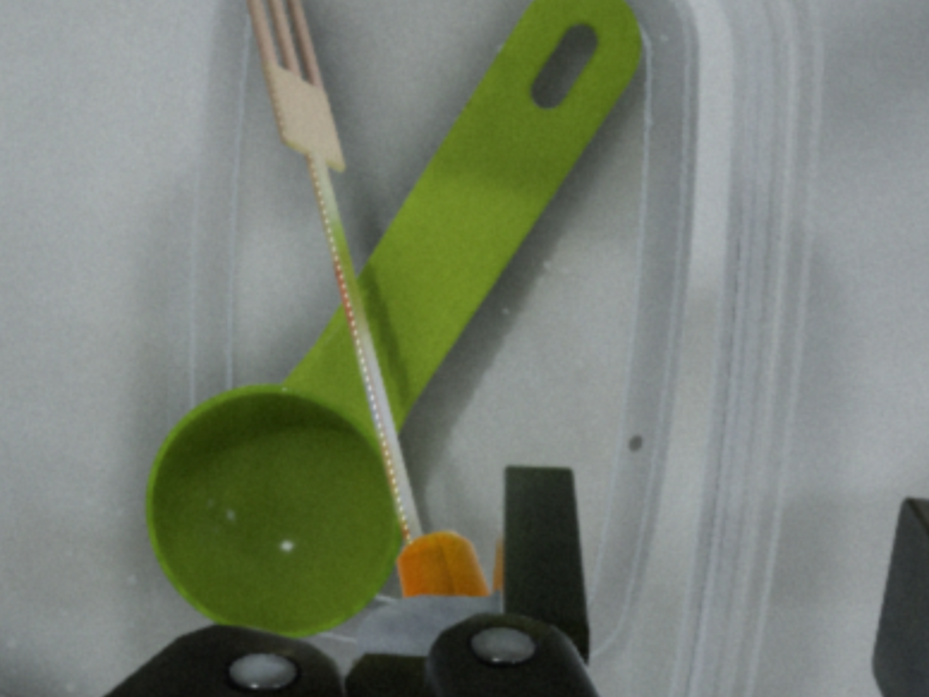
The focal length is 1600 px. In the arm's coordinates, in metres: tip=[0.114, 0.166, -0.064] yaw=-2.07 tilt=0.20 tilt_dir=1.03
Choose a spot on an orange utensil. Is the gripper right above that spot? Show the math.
Orange utensil: pixel (427, 554)
Where the gripper would land: (726, 512)
Offset right in the image ≈ -0.038 m
Offset up in the image ≈ -0.018 m
Image right, in the arm's axes = (cos(yaw), sin(yaw)) = (cos(-2.07), sin(-2.07)) = (-0.479, -0.878)
Image up, in the arm's axes = (-sin(yaw), cos(yaw)) = (0.878, -0.479)
Move = offset right × image right + offset up × image up = -0.038 × (-0.479, -0.878) + (-0.018) × (0.878, -0.479) = (0.002, 0.042) m
Goal = tip + move = (0.114, 0.166) + (0.002, 0.042) = (0.116, 0.208) m
Length of the move = √(0.002² + 0.042²) = 0.042 m
Lined up (within 0.02 m)? 0.042 ≥ 0.02, so no
